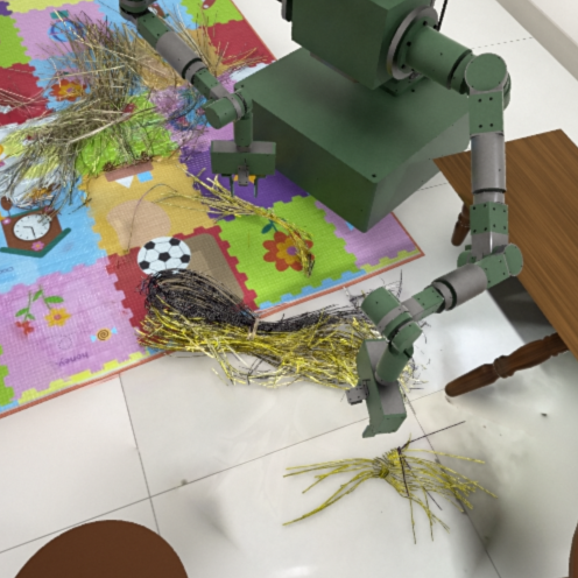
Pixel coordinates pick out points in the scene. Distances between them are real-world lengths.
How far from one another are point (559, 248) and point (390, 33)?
0.61 meters

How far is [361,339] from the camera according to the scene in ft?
4.68

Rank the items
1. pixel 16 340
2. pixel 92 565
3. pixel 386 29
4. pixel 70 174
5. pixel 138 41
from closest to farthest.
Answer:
pixel 92 565, pixel 386 29, pixel 16 340, pixel 70 174, pixel 138 41

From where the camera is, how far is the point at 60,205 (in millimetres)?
1668

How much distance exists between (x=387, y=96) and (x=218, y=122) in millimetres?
587

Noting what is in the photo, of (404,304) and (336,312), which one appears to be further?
(336,312)

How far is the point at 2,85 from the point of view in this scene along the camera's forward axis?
76.60 inches

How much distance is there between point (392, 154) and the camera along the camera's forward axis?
1.50 meters

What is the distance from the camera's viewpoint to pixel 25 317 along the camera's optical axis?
1.46 m

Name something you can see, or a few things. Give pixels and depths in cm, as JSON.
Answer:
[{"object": "wooden furniture", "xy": [486, 372], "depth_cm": 131.7}]

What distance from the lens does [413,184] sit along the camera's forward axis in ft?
5.38

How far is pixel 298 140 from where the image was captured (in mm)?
1554

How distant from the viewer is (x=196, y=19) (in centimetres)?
222.1

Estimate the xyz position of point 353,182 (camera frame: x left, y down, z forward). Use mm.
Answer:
(-163, -269, 1493)

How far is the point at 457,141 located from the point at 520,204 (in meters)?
0.40

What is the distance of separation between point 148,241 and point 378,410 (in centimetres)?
85.9

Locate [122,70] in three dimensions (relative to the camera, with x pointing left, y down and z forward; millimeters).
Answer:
(551, -726, 1998)

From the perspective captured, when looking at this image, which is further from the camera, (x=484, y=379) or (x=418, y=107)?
(x=418, y=107)
